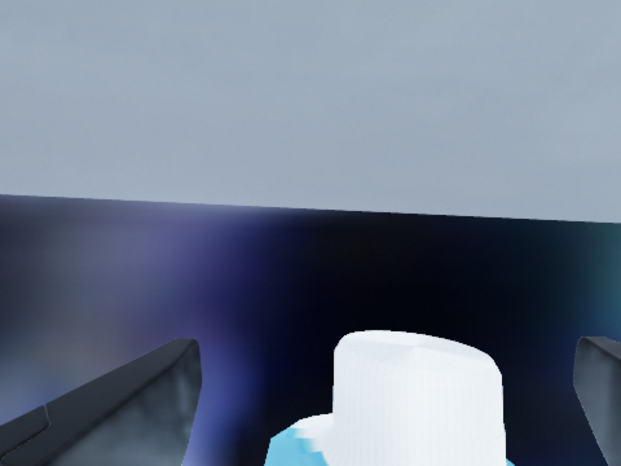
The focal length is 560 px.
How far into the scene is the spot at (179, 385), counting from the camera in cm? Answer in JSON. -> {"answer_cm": 9.5}
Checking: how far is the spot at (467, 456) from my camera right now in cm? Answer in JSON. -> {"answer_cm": 9.2}
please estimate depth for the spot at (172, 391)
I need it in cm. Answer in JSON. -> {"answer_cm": 9.2}
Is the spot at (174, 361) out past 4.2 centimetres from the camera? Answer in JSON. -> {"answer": true}
